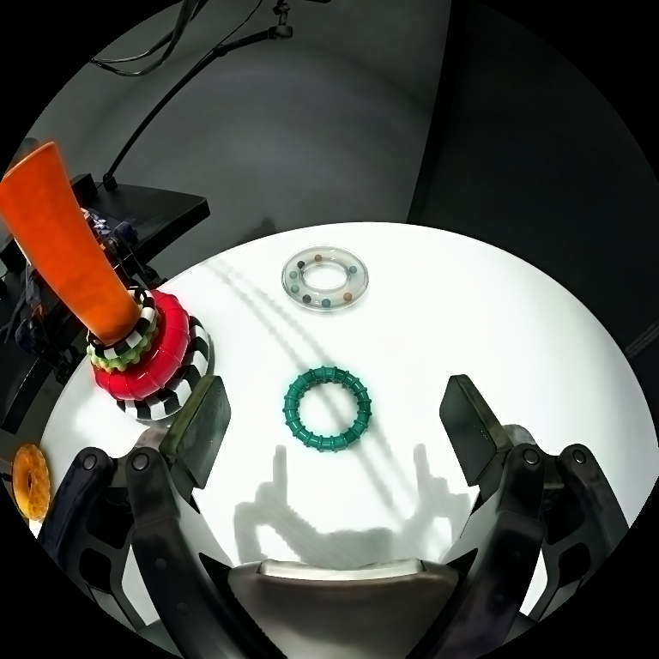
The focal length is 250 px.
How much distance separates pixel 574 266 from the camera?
1.895 feet

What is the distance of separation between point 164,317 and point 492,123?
57.05 inches

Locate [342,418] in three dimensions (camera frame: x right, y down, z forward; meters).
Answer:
(0.010, 0.064, 0.171)

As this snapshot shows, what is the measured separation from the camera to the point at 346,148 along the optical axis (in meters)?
1.14

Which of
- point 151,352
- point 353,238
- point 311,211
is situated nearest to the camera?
point 151,352

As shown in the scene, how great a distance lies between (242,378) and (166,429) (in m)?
0.12

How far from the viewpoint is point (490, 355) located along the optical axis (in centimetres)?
20.2

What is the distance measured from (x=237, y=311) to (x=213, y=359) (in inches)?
2.06

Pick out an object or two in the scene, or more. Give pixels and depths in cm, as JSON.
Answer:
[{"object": "green toy", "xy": [364, 402], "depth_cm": 16.6}, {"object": "red ring", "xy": [155, 363], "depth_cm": 13.3}, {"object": "small striped ring", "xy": [133, 291], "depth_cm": 13.7}, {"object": "clear ring", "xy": [292, 280], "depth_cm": 21.4}]

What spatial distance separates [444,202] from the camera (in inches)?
51.41

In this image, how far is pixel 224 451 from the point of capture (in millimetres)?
151

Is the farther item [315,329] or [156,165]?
[156,165]

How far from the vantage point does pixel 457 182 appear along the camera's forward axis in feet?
3.71

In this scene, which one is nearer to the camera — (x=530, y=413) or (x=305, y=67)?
(x=530, y=413)

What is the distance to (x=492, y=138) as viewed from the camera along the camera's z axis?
762mm

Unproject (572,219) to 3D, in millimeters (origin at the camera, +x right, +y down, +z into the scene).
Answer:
(891, -404, 529)

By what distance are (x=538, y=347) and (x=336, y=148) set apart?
1397mm

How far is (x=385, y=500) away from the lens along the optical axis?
0.450 ft
